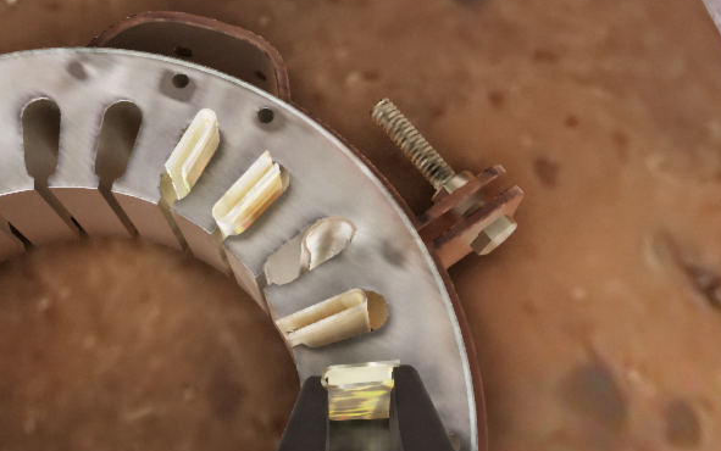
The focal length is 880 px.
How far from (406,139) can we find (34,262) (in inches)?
3.16

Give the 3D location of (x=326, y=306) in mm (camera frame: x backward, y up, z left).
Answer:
(-142, -13, 6)

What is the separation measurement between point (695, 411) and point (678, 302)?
0.022 meters

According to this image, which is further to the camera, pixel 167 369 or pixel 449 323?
pixel 167 369

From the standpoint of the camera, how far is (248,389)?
172 millimetres

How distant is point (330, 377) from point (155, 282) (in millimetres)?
62

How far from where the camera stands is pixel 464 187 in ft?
0.526

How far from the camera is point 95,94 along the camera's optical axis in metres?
0.160

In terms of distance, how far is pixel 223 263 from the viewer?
0.169 m

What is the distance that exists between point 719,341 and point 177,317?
109 mm

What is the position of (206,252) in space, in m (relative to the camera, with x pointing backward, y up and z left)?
(-0.171, -0.005, 0.030)

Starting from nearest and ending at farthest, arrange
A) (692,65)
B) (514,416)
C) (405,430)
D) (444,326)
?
(405,430) → (444,326) → (514,416) → (692,65)

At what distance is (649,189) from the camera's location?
188 mm

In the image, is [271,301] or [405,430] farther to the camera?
[271,301]

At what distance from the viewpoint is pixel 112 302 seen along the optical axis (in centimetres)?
17.7

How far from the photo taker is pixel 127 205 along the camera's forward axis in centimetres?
16.0

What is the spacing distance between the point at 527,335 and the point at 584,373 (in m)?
0.013

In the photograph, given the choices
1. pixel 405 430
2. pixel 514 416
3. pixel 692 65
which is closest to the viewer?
pixel 405 430

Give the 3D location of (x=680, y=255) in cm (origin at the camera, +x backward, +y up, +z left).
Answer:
(-18.3, -0.6, -6.6)

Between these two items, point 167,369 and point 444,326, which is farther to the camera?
point 167,369

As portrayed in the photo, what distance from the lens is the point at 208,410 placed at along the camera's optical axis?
6.73 inches

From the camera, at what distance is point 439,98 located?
19.4cm

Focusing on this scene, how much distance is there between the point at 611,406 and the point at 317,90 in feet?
0.296
